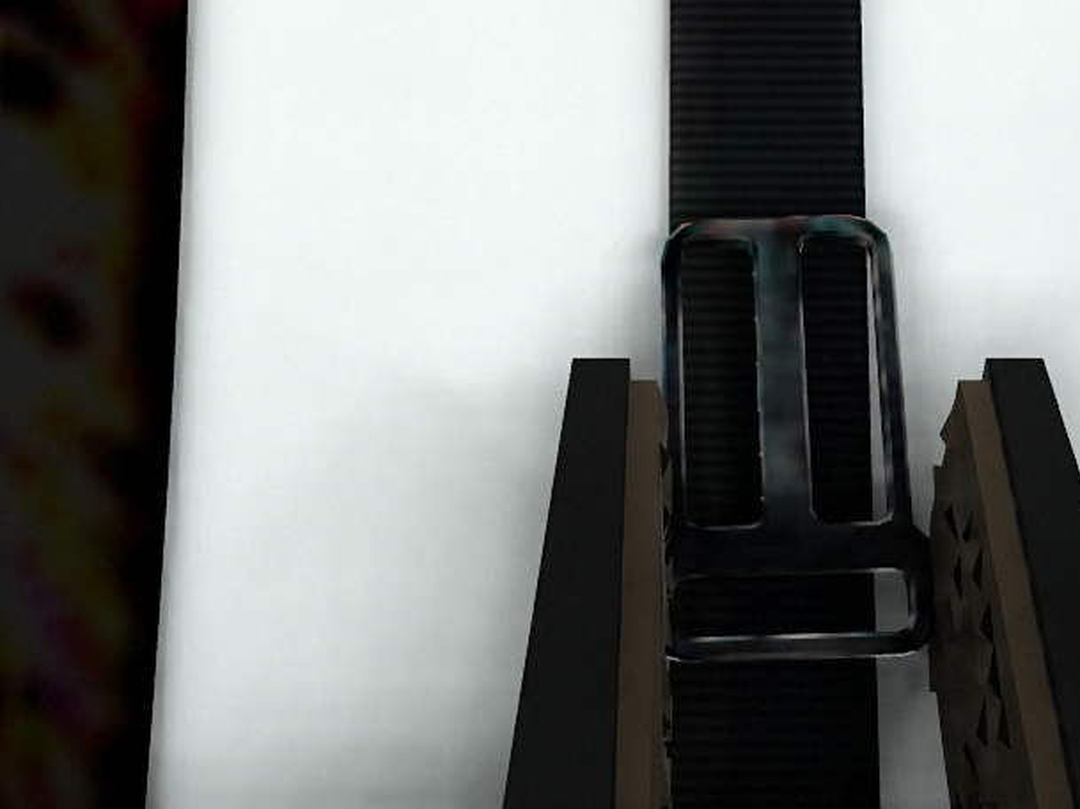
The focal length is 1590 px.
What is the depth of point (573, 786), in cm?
8.9
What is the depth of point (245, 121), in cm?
14.1
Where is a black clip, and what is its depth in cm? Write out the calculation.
Pixel: (837, 549)
Opposite edges: (787, 216), (801, 659)
Size in pixels = √((801 − 787)² + (659 − 216)²) = 443 px
True size ≈ 3.6 cm
Depth = focal length × true size ÷ size in pixels = 1590 × 3.6 ÷ 443 = 12.9 cm
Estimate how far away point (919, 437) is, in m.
0.136
